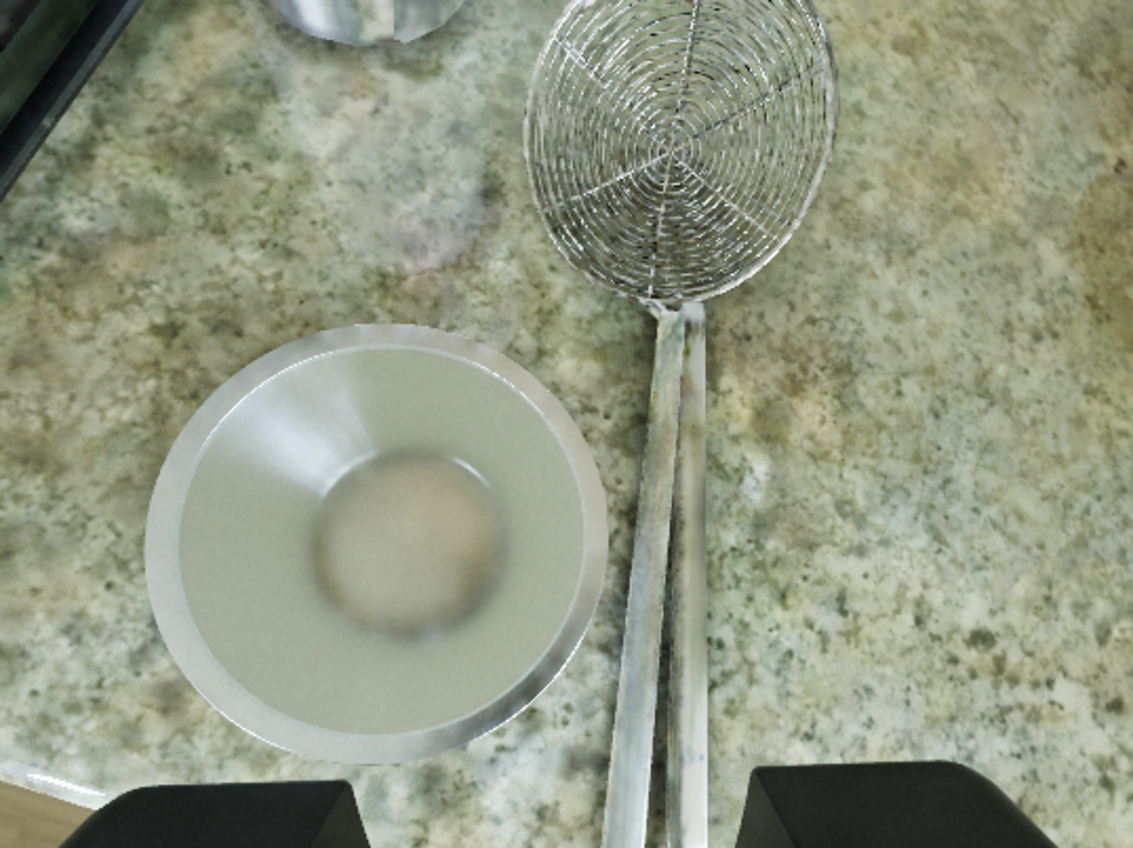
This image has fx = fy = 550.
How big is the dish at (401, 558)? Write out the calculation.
Real span ≈ 14.0 cm
Edges: (145, 544), (608, 544)
Apparent span = 608 − 145 = 463 px
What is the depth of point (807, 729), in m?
0.241
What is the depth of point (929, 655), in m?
0.257
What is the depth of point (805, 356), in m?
0.271
